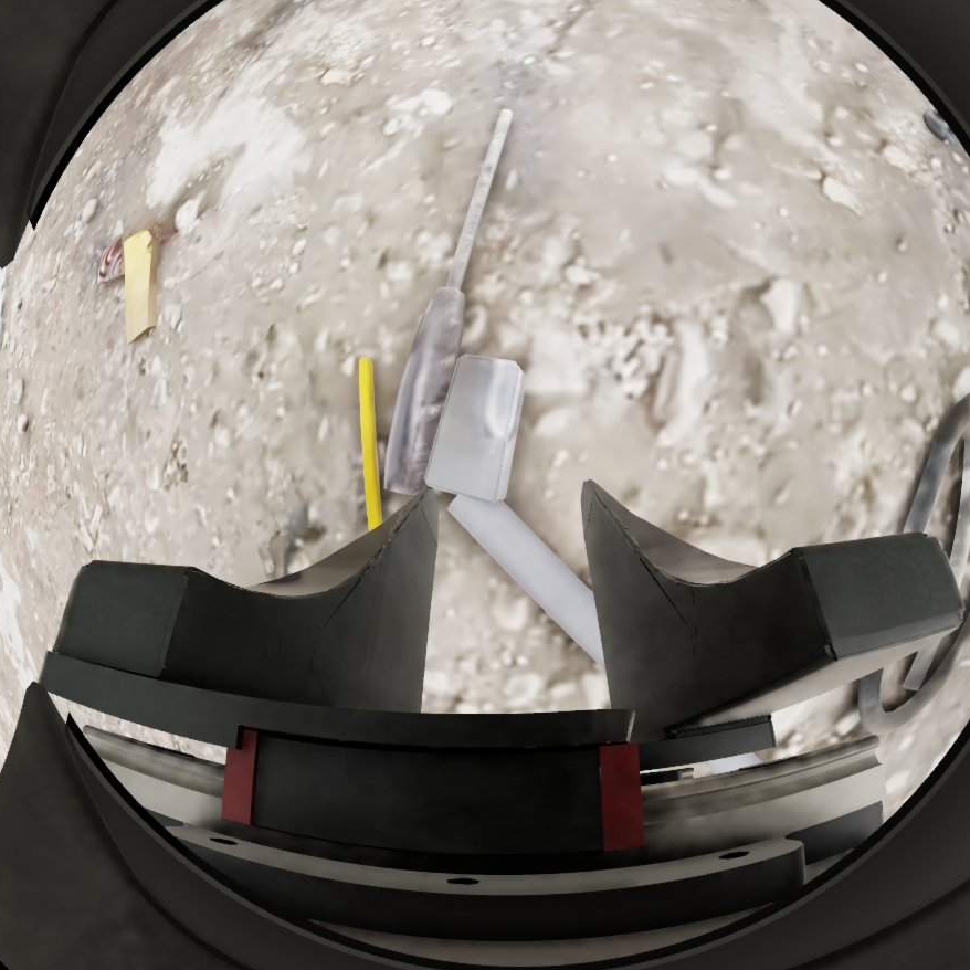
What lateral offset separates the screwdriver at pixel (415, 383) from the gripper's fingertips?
left by 1.7 inches

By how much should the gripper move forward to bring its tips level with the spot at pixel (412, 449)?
2.6 inches

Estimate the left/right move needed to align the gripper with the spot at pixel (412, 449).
left by 1.8 inches

